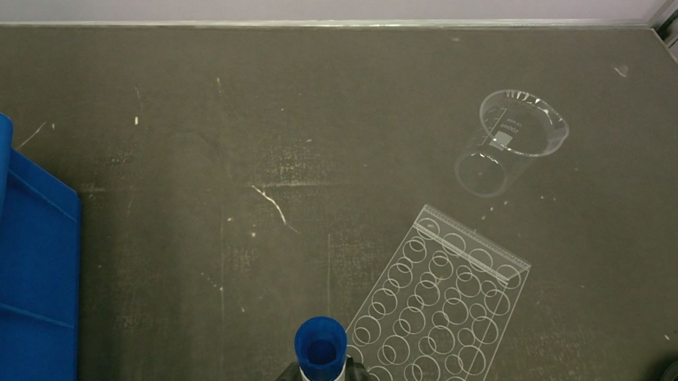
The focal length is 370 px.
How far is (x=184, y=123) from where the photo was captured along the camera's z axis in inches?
12.22

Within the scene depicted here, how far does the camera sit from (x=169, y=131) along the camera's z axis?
30.5 centimetres

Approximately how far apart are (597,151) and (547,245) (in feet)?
0.384

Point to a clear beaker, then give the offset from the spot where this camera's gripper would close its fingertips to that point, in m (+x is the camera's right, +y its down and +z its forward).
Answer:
(490, 157), offset (0.109, -0.073, 0.144)

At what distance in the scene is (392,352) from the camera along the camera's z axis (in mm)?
236

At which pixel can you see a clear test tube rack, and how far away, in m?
[474,302], 0.221 m

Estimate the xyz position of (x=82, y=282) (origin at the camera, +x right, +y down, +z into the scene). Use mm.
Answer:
(-166, 59, 241)

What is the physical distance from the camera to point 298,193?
286 millimetres

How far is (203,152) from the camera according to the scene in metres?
0.298

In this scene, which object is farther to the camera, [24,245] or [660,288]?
[660,288]

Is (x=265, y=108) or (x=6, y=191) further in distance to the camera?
(x=265, y=108)

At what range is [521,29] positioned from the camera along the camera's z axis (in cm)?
41.0

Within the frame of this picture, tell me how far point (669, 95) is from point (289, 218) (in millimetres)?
400

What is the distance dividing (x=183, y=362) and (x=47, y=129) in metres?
0.218

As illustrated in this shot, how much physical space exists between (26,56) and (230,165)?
22.0 cm

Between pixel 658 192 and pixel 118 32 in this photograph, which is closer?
pixel 658 192

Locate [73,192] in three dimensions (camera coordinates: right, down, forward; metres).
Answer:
(-0.183, 0.002, 0.257)

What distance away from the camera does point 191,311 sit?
9.37 inches

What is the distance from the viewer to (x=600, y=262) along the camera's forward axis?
27.8 centimetres
